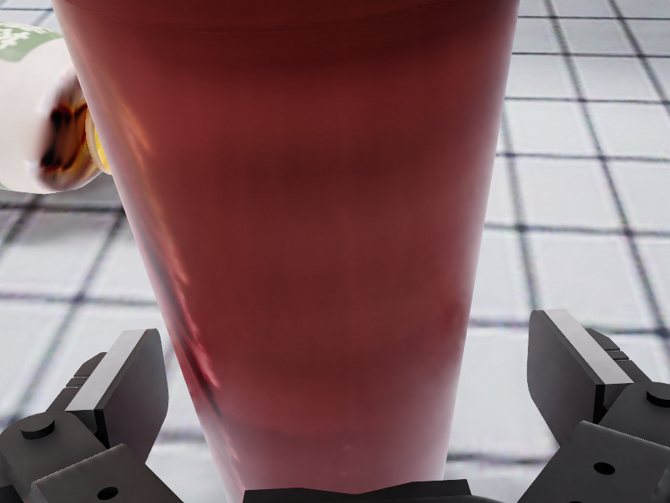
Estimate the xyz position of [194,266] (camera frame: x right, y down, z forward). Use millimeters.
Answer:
(-18, 2, 81)

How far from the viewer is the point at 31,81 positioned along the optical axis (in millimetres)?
217

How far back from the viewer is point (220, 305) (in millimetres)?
84

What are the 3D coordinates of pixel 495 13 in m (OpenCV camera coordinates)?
(0.017, -0.025, 0.066)

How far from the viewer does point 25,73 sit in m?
0.22

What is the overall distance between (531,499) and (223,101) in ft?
0.18

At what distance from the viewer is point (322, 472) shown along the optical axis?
0.11 metres

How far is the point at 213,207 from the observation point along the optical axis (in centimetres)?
7.2

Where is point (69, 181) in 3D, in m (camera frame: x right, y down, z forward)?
(-0.100, -0.026, 0.240)

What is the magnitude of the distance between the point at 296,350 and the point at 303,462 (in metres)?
0.03

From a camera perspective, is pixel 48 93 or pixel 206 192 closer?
pixel 206 192

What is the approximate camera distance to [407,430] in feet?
0.36

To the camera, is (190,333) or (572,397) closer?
(190,333)

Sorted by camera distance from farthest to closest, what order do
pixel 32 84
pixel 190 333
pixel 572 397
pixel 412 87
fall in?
pixel 32 84
pixel 572 397
pixel 190 333
pixel 412 87

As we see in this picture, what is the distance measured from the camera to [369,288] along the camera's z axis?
0.08 m

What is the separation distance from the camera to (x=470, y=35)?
0.211ft

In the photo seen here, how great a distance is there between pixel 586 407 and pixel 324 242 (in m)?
0.07

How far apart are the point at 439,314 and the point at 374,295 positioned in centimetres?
1.6

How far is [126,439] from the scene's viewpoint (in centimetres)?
12.0

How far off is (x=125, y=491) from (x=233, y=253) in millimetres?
33

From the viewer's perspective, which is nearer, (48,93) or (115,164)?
(115,164)

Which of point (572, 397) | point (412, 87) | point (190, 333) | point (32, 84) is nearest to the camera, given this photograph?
point (412, 87)

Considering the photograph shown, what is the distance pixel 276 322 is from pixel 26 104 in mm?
175
